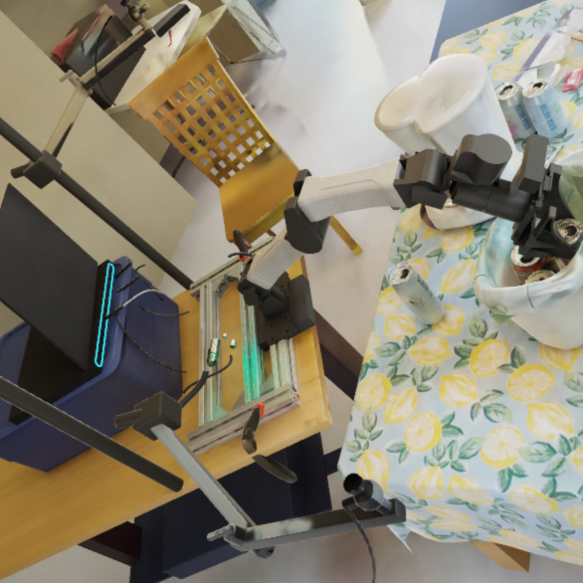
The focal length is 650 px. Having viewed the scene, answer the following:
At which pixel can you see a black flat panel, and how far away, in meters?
(52,274), 1.488 meters

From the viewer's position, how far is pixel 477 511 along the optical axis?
114.9 centimetres

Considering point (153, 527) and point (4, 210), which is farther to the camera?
point (153, 527)

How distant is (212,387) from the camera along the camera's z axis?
145.7 centimetres

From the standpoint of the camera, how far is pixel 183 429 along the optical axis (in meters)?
1.49

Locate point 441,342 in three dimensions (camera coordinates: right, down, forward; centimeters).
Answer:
(29.6, 10.1, 128.7)

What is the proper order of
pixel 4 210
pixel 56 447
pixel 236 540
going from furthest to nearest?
pixel 56 447
pixel 4 210
pixel 236 540

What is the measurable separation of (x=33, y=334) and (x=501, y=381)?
1138 mm

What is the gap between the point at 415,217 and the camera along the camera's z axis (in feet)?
5.05

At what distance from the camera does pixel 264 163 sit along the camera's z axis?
2732 mm

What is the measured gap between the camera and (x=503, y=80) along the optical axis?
64.49 inches

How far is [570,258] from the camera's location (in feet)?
3.29

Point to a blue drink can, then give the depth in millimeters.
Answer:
(543, 104), 1356 millimeters

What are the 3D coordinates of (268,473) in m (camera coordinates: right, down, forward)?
(-0.069, 0.538, 1.936)

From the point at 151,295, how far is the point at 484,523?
3.130 feet

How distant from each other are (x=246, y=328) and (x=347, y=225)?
4.951 feet

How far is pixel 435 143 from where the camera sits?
1.23m

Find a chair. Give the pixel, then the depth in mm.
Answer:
(259,192), 2620 mm

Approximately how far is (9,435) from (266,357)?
0.65m

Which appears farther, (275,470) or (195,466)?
(275,470)
